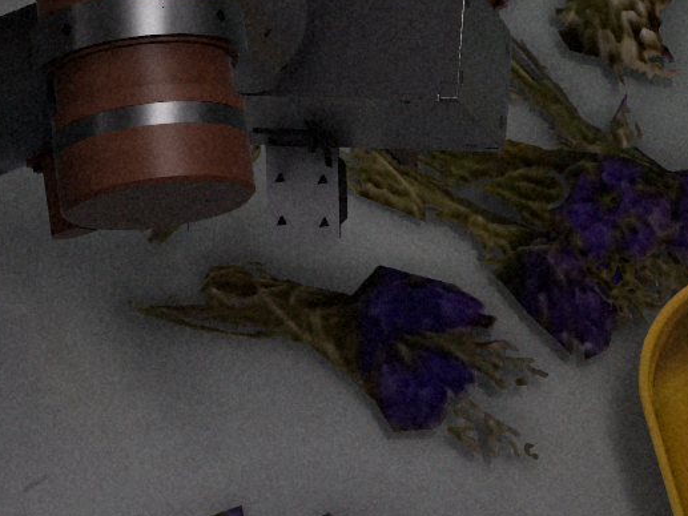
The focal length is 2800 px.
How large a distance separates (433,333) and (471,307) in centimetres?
2.5

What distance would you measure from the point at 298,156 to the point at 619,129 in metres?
0.275

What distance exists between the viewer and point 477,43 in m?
0.952

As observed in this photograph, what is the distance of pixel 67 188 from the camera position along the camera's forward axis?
2.572ft

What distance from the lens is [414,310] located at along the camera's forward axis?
47.94 inches

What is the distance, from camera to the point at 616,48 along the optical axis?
1.252 meters

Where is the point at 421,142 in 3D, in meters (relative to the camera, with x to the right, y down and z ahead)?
(0.027, -0.041, 1.000)

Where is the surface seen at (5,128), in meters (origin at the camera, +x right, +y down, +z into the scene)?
(-0.098, -0.038, 0.814)

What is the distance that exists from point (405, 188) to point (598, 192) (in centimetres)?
8.6

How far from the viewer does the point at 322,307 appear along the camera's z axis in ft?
4.019

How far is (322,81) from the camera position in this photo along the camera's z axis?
3.079ft

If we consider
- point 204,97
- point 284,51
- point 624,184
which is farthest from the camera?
point 624,184

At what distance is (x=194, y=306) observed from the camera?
1244 millimetres

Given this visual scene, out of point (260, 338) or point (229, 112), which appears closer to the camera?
point (229, 112)

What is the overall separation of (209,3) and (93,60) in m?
0.036

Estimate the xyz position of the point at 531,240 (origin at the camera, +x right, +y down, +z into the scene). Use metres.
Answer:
(0.083, -0.008, 1.237)

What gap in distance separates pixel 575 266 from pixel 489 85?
26.1 cm

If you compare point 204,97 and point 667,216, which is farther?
point 667,216

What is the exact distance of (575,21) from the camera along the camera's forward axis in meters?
1.251

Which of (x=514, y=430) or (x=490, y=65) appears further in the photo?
(x=514, y=430)

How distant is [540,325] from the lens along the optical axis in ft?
4.055

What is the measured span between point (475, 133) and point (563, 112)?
28.4 cm

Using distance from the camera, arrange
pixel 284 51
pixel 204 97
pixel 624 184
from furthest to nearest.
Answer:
pixel 624 184 → pixel 284 51 → pixel 204 97
